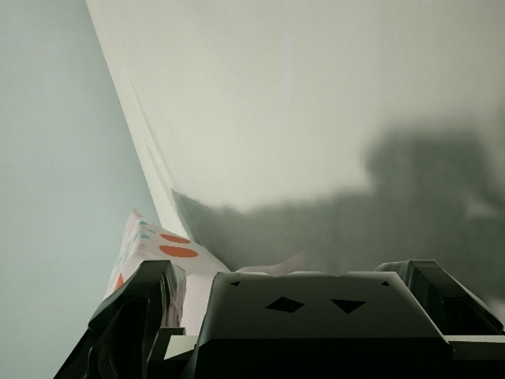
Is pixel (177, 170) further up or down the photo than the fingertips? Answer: Up
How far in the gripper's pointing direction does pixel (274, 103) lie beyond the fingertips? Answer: About 11.3 cm
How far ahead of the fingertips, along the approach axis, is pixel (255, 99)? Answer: About 14.0 cm
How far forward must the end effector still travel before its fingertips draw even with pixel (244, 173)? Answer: About 21.2 cm
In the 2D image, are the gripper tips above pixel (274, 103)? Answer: No
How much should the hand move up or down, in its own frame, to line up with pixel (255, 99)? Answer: 5.2 cm up
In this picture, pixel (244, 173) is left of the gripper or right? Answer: Left
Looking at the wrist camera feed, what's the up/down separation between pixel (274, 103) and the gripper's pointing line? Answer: 5.1 cm up
